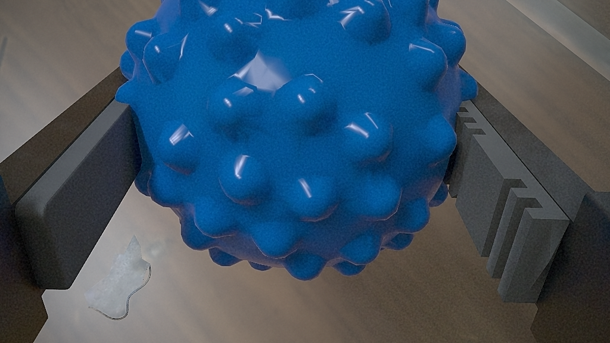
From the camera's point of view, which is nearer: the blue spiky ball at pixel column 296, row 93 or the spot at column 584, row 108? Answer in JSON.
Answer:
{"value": "blue spiky ball at pixel column 296, row 93"}
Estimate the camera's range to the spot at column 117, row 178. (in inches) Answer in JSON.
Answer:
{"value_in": 2.6}
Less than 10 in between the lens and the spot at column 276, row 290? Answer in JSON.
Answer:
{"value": true}
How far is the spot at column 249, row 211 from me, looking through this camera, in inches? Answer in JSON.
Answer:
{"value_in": 2.5}
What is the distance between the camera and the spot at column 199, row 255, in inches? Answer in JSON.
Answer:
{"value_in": 6.8}
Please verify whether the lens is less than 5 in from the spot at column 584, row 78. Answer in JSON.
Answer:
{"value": false}
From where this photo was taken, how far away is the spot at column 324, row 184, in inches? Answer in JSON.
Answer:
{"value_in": 2.4}
